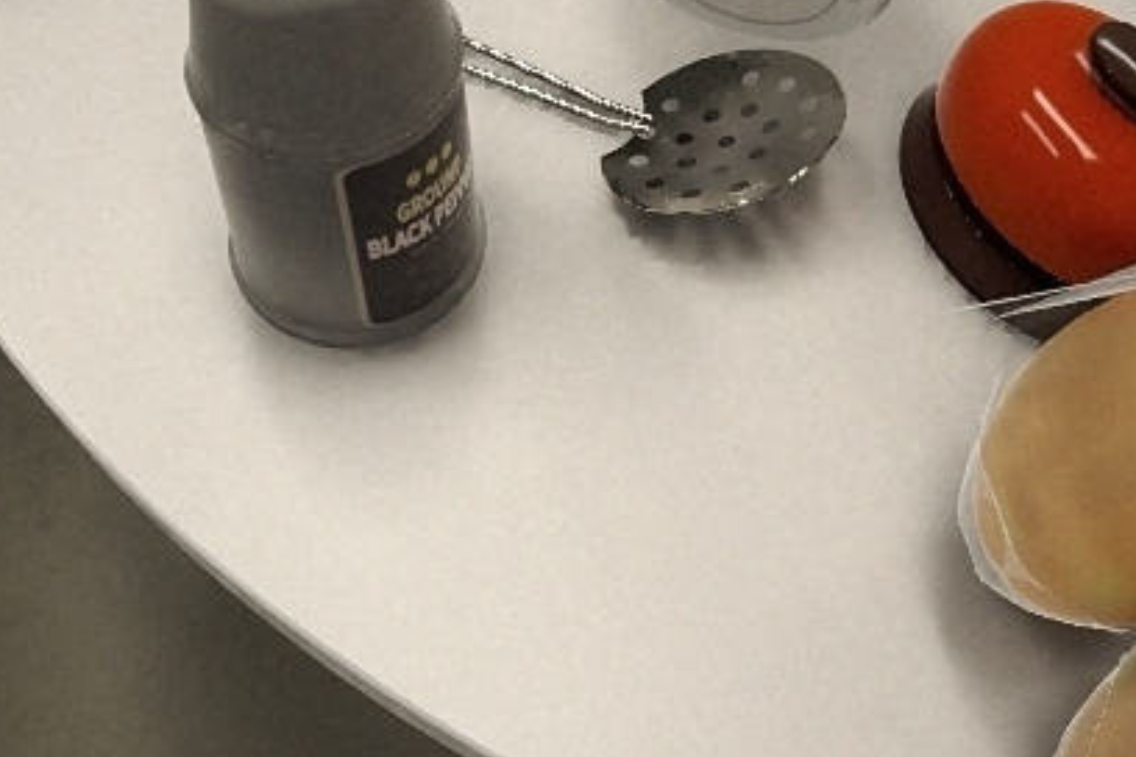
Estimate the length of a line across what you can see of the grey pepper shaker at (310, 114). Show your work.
Actual span ≈ 3.6 cm
Endpoints: (206, 140), (464, 76)
Span in pixels = √((464 - 206)² + (140 - 76)²) = 266 px
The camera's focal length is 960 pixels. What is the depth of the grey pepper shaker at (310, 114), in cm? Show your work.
Distance = focal length × actual span / span in pixels = 960 × 3.6 / 266 = 13.0 cm
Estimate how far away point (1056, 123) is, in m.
0.135
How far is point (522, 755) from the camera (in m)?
0.127
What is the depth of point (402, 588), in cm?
14.0
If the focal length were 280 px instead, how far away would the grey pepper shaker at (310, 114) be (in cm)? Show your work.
Distance = focal length × actual span / span in pixels = 280 × 3.6 / 266 = 3.8 cm
